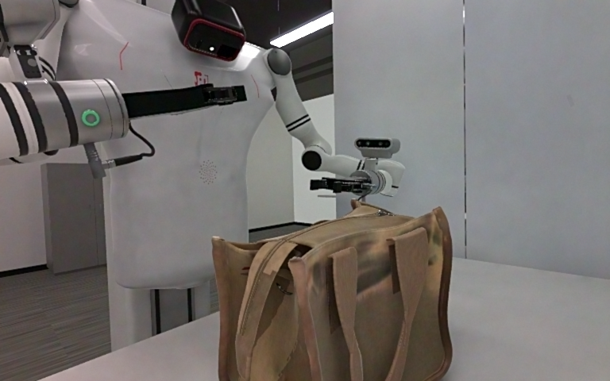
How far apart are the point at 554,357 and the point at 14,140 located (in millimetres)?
629

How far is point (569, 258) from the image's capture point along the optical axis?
2.496 feet

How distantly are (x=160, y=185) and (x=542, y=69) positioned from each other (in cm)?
92.6

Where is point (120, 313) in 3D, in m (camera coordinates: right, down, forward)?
(-0.420, 0.279, 0.714)

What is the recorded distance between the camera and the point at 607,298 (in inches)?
23.46

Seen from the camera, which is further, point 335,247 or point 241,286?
point 241,286

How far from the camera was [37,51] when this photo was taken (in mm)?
255

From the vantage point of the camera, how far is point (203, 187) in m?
0.621

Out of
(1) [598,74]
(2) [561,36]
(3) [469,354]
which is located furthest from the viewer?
(2) [561,36]

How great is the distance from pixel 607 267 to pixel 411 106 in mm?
624

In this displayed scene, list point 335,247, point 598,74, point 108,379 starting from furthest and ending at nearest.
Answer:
point 598,74 > point 108,379 > point 335,247

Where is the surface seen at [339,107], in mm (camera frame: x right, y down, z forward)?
(121, -290, 1096)

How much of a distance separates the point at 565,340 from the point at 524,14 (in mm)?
778

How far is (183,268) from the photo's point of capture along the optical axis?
60.1cm

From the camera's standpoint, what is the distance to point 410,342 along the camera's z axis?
0.349 m

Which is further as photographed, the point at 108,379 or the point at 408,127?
the point at 408,127

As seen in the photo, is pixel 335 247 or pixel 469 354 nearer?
pixel 335 247

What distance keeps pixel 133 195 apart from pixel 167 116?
0.153m

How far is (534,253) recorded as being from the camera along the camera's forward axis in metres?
0.813

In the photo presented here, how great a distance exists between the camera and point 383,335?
1.039 ft

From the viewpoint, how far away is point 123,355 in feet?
1.449

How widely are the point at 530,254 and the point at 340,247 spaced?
0.797 meters

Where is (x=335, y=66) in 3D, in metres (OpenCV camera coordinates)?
(0.107, -0.433, 1.094)
